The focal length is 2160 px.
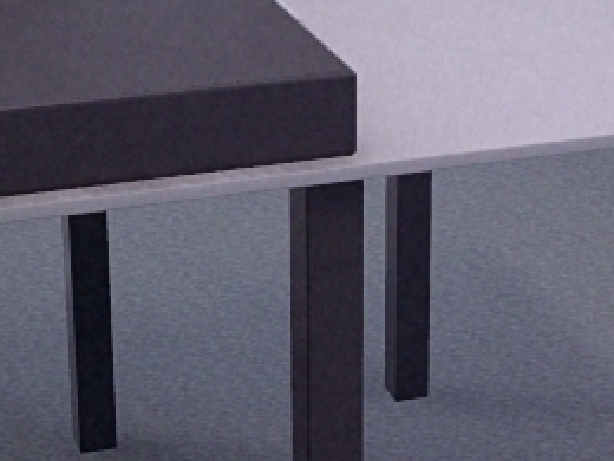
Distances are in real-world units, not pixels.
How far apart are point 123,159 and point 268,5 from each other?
0.189 m

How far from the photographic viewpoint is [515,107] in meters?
1.297

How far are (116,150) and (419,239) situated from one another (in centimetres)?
90.4

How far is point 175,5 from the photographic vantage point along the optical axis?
131.8cm

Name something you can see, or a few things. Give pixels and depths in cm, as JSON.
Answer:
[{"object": "black rectangular block", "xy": [88, 121], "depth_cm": 116.1}]

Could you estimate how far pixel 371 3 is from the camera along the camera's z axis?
4.934ft

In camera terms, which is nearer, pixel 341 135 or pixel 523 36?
pixel 341 135

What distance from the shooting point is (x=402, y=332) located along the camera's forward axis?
6.826 feet

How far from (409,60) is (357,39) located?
5.6cm

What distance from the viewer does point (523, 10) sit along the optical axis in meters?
1.487

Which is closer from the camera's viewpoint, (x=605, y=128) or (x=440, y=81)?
(x=605, y=128)

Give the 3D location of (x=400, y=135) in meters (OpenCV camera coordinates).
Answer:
(0.054, -0.055, 1.252)

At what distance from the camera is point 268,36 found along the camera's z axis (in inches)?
49.60

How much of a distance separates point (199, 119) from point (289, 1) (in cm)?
34.7

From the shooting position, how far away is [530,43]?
1.416 metres

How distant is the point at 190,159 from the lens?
1.187 metres

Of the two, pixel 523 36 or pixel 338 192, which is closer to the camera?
pixel 338 192

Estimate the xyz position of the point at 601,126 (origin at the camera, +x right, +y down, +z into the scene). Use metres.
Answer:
(0.173, -0.061, 1.265)
